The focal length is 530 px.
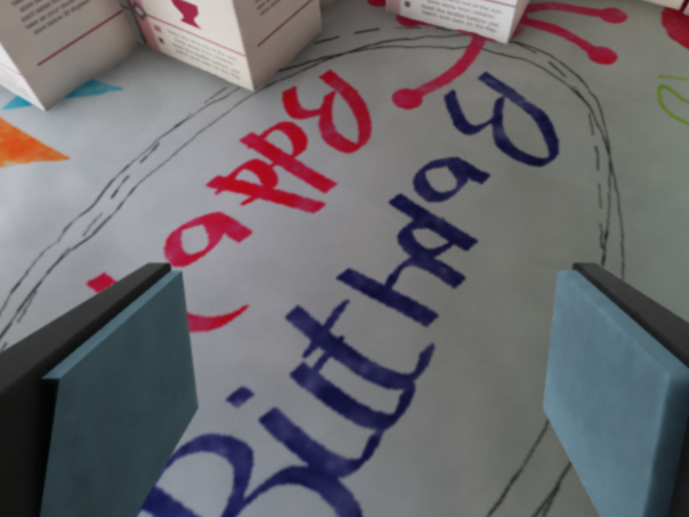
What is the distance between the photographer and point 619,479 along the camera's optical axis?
0.067 m

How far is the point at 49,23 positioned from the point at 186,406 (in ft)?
0.701

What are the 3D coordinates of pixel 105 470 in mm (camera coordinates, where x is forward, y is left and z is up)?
(69, 30, -27)

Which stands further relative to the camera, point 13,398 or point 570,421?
point 570,421

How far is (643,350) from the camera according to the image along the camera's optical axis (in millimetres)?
61

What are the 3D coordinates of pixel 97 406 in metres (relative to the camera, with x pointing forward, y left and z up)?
(0.068, 0.031, -0.018)

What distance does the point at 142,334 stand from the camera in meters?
0.080

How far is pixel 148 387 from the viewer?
0.270 feet

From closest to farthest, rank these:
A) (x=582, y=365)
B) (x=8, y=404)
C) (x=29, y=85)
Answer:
(x=8, y=404) → (x=582, y=365) → (x=29, y=85)

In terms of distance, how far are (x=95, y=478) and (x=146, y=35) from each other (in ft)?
0.848

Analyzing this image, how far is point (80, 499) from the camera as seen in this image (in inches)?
2.52

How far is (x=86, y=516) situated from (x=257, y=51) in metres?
0.220

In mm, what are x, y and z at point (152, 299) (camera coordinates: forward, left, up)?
(84, 29, -6)

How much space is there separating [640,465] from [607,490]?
0.46 inches

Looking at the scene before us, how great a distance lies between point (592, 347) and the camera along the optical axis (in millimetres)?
76

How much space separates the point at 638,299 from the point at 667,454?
0.078 feet

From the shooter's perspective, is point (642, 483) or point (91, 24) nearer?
point (642, 483)

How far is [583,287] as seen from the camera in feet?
0.271

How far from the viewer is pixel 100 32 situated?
26.0 centimetres

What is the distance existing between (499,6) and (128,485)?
10.28 inches

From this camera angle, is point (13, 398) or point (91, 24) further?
point (91, 24)

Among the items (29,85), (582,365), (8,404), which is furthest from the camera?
(29,85)

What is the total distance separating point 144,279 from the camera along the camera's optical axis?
8.8cm
